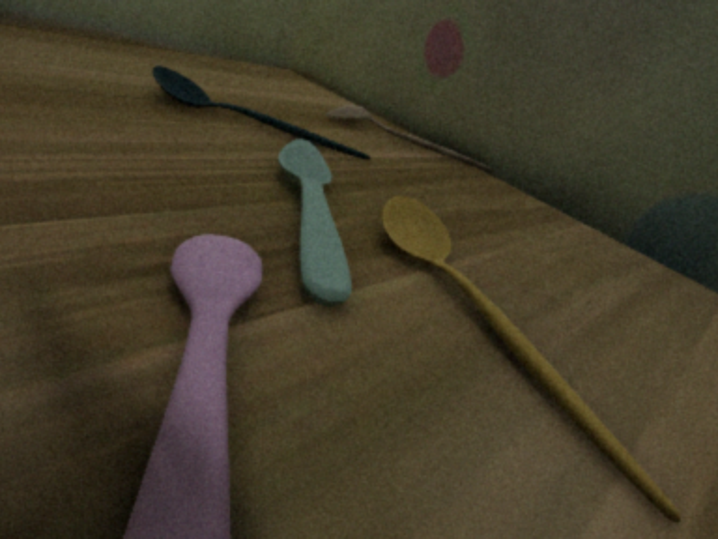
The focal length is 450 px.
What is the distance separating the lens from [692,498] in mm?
146

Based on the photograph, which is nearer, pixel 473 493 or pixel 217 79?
pixel 473 493

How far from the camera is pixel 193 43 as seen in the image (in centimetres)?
50.7

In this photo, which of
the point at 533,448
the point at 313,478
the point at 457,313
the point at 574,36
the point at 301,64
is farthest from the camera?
the point at 301,64

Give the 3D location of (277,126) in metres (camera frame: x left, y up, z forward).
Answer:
(0.063, 0.111, 0.344)

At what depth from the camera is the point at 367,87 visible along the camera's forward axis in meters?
0.524

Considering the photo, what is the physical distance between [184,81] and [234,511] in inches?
13.49

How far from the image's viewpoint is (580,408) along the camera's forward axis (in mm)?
157

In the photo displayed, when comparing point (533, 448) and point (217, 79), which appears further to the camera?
point (217, 79)

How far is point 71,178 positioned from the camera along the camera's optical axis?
198 millimetres

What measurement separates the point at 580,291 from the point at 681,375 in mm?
65

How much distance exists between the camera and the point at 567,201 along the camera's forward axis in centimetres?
40.0

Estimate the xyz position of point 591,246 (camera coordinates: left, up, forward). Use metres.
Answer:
(-0.174, 0.017, 0.340)

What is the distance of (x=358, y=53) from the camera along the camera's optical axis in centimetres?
52.4

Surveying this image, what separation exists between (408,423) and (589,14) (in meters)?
0.377

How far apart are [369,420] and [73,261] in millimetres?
114

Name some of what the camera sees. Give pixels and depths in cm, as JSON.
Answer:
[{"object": "yellow spoon", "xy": [429, 247], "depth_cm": 24.1}, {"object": "mint green spoon", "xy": [316, 257], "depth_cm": 18.1}, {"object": "pink spoon", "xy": [212, 264], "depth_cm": 15.4}, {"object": "light grey spoon", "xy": [352, 109], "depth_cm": 43.4}, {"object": "dark teal spoon", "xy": [180, 87], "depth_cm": 34.8}]

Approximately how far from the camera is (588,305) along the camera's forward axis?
0.812ft
